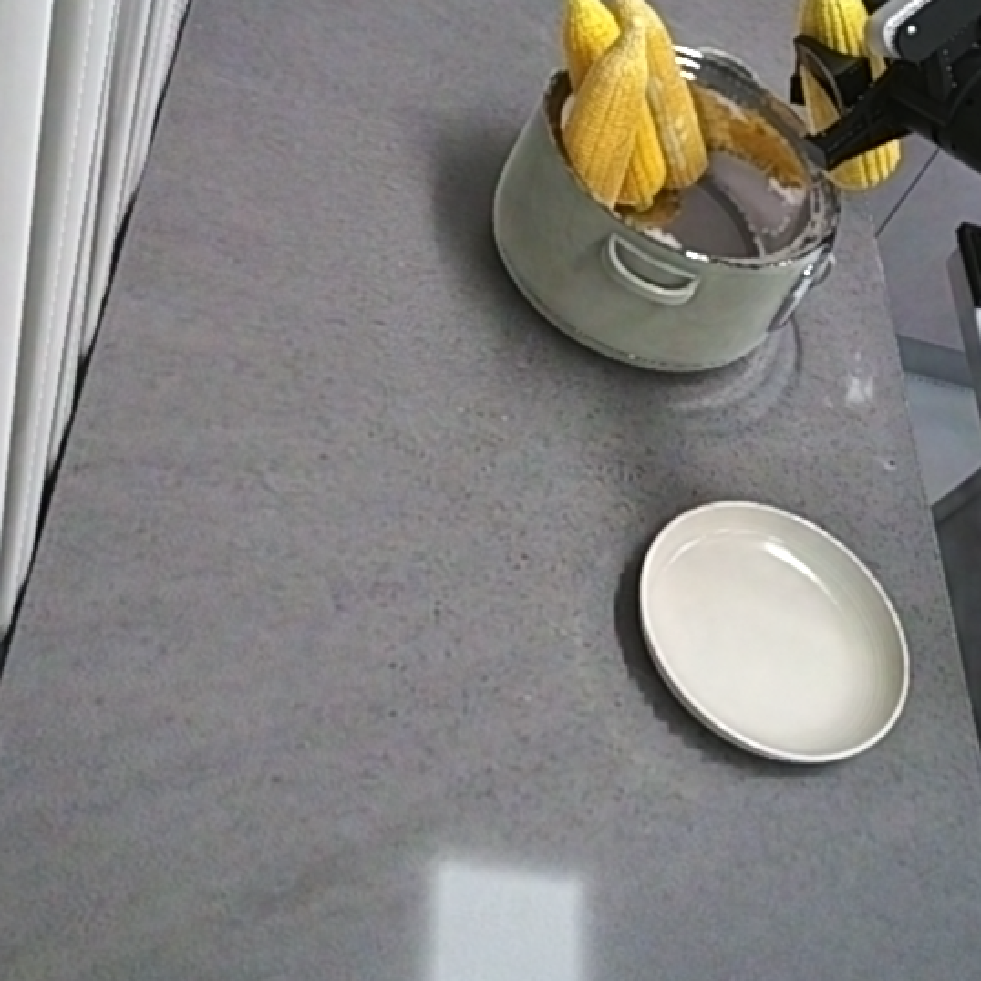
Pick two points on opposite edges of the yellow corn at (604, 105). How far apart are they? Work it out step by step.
Actual span ≈ 4.8 cm
Opposite edges: (576, 96), (639, 117)
Span in the image = sqrt((639 - 576)^2 + (117 - 96)^2) = 66 px
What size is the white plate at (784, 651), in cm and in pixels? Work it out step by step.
Actual span ≈ 20.0 cm
Opposite edges: (665, 527), (878, 740)
Span in the image = sqrt((878 - 665)^2 + (740 - 527)^2) = 301 px
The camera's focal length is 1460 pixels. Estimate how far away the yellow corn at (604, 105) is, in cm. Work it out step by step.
Distance = focal length * actual span / span in the image = 1460 * 4.8 / 66 = 106.2 cm
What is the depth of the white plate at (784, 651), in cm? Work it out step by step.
Distance = focal length * actual span / span in the image = 1460 * 20.0 / 301 = 97.0 cm
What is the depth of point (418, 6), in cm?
133.5
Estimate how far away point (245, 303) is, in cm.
105.1
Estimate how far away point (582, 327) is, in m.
1.095
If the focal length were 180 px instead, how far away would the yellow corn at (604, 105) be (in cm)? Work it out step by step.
Distance = focal length * actual span / span in the image = 180 * 4.8 / 66 = 13.1 cm
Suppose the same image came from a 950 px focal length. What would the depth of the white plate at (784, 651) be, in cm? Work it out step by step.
Distance = focal length * actual span / span in the image = 950 * 20.0 / 301 = 63.1 cm
